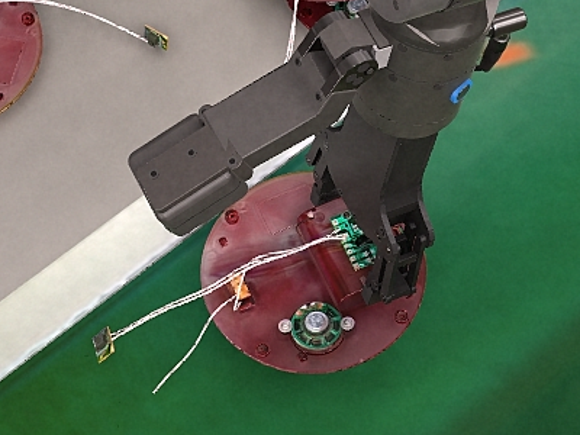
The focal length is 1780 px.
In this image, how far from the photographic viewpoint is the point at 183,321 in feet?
3.407

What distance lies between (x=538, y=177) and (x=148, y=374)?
26.3 centimetres

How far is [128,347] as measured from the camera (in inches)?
40.62

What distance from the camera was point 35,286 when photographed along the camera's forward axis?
104.6 centimetres

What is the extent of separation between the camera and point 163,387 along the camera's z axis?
102.0cm

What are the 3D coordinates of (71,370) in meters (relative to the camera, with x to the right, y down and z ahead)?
(-0.123, 0.087, 1.026)

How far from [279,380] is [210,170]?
0.781ft

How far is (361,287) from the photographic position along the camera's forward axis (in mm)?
973

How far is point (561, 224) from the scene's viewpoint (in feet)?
3.485

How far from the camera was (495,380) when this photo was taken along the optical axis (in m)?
1.018

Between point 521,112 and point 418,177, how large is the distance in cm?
21.3

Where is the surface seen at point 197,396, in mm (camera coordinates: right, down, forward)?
(-52, 101, 1017)

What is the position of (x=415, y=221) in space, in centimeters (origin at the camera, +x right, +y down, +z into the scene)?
(6.5, 0.2, 92.5)

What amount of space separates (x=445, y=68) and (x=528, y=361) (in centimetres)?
27.4

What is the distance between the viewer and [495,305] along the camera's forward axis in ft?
3.409

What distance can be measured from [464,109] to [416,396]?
193 mm

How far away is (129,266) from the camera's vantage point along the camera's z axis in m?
1.052
